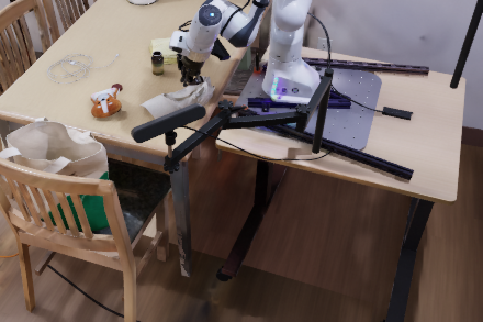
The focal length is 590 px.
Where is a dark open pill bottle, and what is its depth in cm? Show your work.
Pixel: (158, 67)
Endpoints: (158, 50), (158, 75)
Size in the image = 75 - 50 = 25 px
Real size ≈ 9.3 cm
Distance = focal length * real size / size in the image = 590 * 9.3 / 25 = 219.5 cm
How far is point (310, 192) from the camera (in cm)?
286.6
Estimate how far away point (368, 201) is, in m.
2.82
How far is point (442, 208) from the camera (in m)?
2.79
